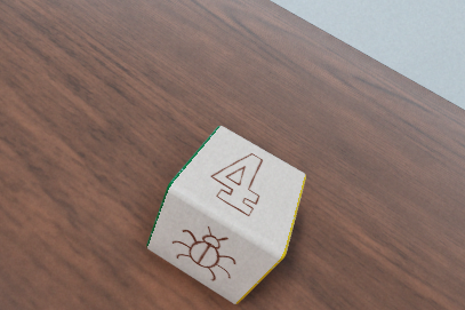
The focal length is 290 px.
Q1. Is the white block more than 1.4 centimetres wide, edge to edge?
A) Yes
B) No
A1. A

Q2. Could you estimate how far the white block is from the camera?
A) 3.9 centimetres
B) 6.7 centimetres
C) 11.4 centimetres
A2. B

